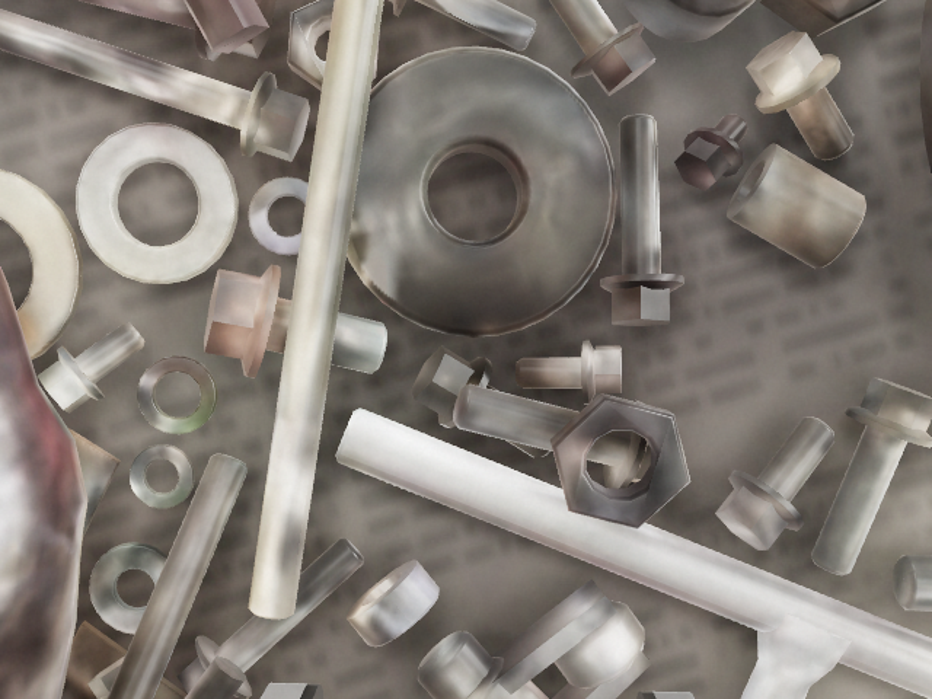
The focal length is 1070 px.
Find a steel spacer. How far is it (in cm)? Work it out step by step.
Pixel: (409, 599)
Edge pixels: (359, 633), (429, 576)
Size in pixels = √((429 − 359)² + (633 − 576)²) = 90 px
Physical size ≈ 1.3 cm
Depth = focal length × physical size ÷ size in pixels = 1070 × 1.3 ÷ 90 = 15.5 cm
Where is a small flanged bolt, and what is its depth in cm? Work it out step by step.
Pixel: (61, 385)
Edge pixels: (54, 400), (130, 324)
Size in pixels = √((130 − 54)² + (400 − 324)²) = 107 px
Physical size ≈ 1.5 cm
Depth = focal length × physical size ÷ size in pixels = 1070 × 1.5 ÷ 107 = 15.0 cm
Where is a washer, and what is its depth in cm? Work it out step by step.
Pixel: (213, 216)
Edge pixels: (89, 158), (225, 249)
Size in pixels = √((225 − 89)² + (249 − 158)²) = 164 px
Physical size ≈ 2.3 cm
Depth = focal length × physical size ÷ size in pixels = 1070 × 2.3 ÷ 164 = 15.0 cm
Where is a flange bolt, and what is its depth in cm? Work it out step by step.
Pixel: (874, 463)
Edge pixels: (858, 554), (898, 384)
Size in pixels = √((898 − 858)² + (554 − 384)²) = 175 px
Physical size ≈ 2.6 cm
Depth = focal length × physical size ÷ size in pixels = 1070 × 2.6 ÷ 175 = 15.9 cm
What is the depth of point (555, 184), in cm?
14.8
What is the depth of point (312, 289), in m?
0.14
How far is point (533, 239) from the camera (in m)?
0.15
